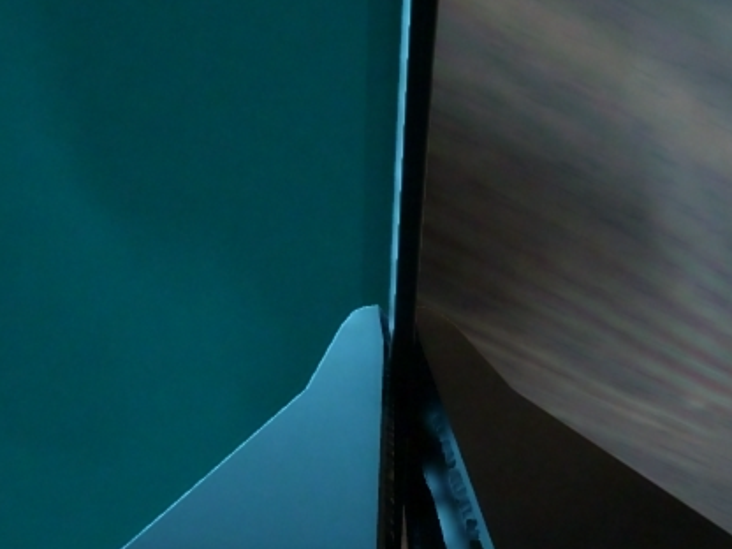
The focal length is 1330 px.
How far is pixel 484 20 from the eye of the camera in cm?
19.6

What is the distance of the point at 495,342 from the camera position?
9.66 inches

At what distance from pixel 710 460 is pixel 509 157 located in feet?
0.27

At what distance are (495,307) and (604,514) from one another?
0.444 ft

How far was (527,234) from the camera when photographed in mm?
225

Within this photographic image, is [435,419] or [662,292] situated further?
[662,292]

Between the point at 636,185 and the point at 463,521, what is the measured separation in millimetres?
117

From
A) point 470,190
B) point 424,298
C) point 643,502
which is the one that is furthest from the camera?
point 424,298

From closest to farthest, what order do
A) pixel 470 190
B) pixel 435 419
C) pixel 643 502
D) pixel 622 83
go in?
pixel 643 502, pixel 435 419, pixel 622 83, pixel 470 190

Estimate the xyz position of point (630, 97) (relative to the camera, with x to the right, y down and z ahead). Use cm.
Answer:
(4.0, -2.7, 20.0)

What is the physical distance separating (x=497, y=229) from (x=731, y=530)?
0.297 ft

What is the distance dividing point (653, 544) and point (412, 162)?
1.41 inches

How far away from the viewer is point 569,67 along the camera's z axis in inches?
7.82

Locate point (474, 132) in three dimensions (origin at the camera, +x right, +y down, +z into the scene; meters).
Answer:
(0.017, -0.023, 0.211)

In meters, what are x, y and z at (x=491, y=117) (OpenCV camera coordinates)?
(0.020, -0.025, 0.208)

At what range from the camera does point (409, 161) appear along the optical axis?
110 mm

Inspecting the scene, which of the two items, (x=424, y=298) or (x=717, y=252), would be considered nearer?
(x=717, y=252)

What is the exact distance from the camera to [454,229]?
227 mm

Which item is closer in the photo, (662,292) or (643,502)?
(643,502)

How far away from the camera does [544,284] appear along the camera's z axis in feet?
0.76

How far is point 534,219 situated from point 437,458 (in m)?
0.10

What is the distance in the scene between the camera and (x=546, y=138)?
0.21m

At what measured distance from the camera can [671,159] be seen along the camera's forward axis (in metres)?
0.21
